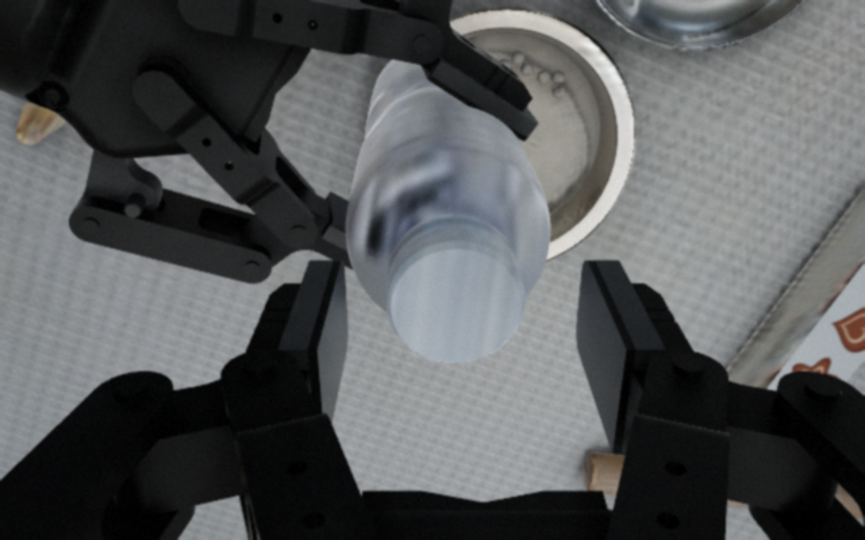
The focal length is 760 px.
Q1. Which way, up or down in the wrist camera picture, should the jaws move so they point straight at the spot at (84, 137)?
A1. Up.

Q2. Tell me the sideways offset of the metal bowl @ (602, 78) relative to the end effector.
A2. 3.0in to the right.

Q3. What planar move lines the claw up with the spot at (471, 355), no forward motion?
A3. 0.1in to the right, 0.7in down.

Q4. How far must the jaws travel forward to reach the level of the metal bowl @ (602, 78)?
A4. 9.2in.

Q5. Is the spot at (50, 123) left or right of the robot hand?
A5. Left.

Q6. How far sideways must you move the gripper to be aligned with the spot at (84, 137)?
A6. 4.0in to the left.

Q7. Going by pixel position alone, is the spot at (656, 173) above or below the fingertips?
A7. Above.

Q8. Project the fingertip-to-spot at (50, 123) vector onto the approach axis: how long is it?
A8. 9.8in.

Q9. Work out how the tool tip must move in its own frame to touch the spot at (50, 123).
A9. 8.1in to the left, 1.3in down, 9.8in forward.

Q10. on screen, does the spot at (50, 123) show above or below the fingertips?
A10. Above.

